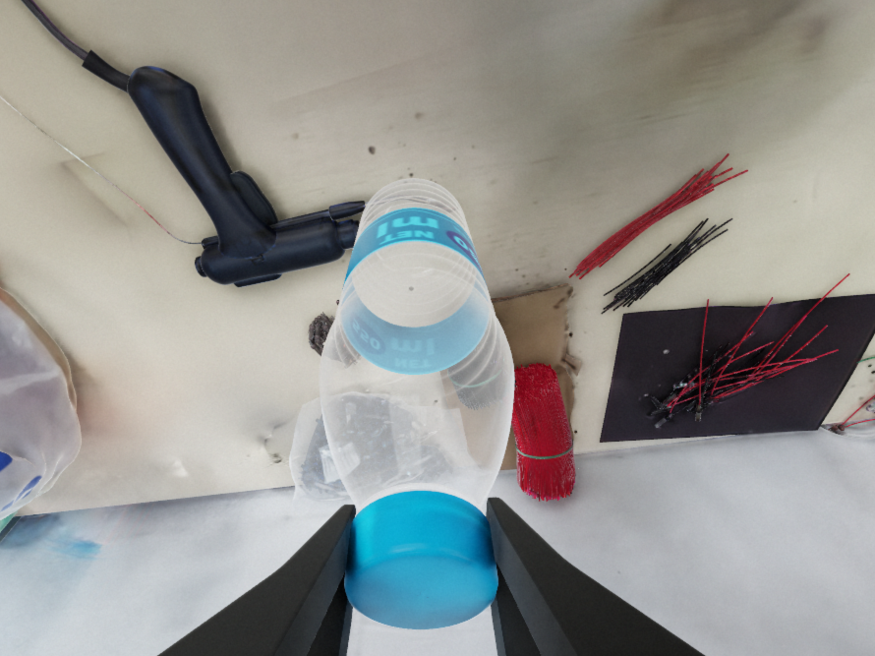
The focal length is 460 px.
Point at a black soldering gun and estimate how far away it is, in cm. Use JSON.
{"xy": [238, 217], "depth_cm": 31.7}
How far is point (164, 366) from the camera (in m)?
0.42
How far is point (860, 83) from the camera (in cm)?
28.2
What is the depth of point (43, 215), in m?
0.34
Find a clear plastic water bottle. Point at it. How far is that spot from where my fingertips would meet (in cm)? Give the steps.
Where the fingertips would meet: at (420, 522), depth ≈ 11.2 cm
Clear plastic water bottle: at (421, 386), depth ≈ 11.4 cm
Forward = object depth − fingertip depth = 11.4 − 11.2 = 0.2 cm
Right of the fingertips ≈ 0.0 cm
Down from the fingertips ≈ -3.3 cm
Distance = √(forward² + right² + down²) = √(0.2² + 0.0² + (-3.3)²) = 3.3 cm
